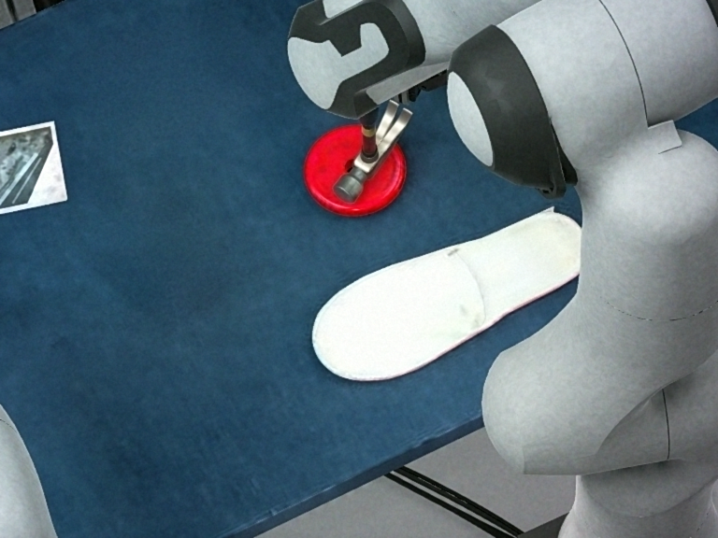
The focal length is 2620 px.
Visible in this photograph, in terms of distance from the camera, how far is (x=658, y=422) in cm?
192.0

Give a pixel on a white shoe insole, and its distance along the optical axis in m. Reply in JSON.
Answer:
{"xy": [451, 309], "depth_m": 2.393}

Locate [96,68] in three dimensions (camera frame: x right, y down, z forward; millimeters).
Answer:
(-256, -196, 2559)

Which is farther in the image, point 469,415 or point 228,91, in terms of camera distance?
point 228,91

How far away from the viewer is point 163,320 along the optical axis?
2.421m

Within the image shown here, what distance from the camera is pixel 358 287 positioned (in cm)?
241.5

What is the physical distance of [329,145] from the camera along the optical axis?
8.146 ft

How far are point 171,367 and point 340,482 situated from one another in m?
0.195

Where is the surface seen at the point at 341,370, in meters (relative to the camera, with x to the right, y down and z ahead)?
(-0.016, 0.092, 2.377)

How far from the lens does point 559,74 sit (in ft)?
5.527

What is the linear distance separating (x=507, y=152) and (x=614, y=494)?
443 mm

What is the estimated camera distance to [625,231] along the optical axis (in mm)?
1717

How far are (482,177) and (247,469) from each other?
366 mm

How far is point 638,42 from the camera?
169.1 centimetres

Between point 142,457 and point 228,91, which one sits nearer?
point 142,457

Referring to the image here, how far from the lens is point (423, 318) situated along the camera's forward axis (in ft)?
7.845

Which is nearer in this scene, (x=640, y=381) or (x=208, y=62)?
(x=640, y=381)

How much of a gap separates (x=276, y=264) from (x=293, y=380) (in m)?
0.122
